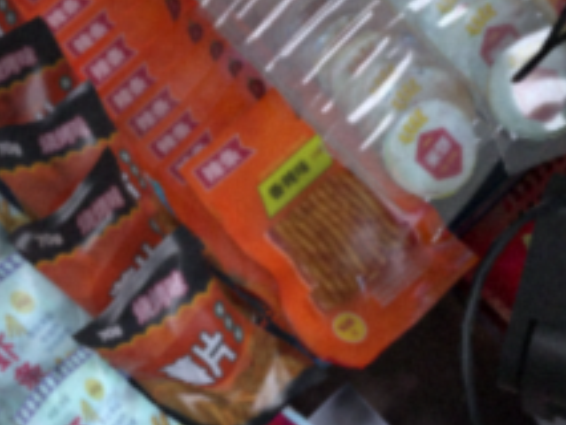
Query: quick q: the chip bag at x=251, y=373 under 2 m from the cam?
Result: Yes.
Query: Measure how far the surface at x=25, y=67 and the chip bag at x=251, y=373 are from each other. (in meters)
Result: Going straight from the surface at x=25, y=67 to the chip bag at x=251, y=373 covers 0.30 m.
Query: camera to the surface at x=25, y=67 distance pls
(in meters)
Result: The surface at x=25, y=67 has a depth from the camera of 1.44 m.
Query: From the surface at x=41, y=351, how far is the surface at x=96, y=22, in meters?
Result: distance from the surface at x=41, y=351 to the surface at x=96, y=22 is roughly 0.28 m
